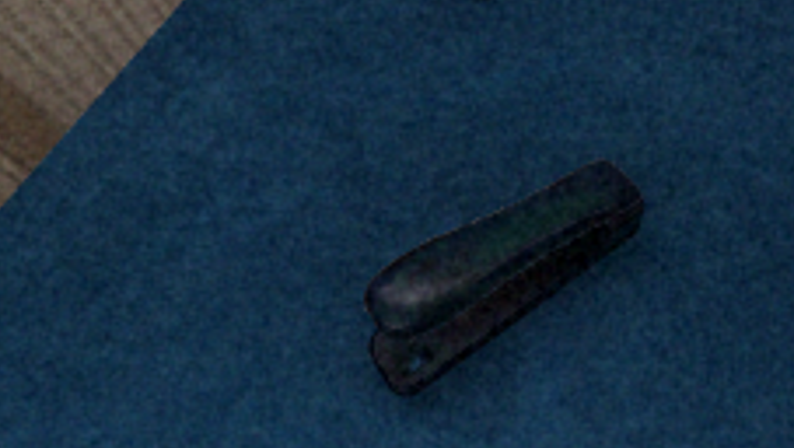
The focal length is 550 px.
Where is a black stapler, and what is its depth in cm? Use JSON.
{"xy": [505, 246], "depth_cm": 18.7}
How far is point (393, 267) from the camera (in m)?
0.181
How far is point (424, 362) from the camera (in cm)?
20.6
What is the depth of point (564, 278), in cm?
21.9
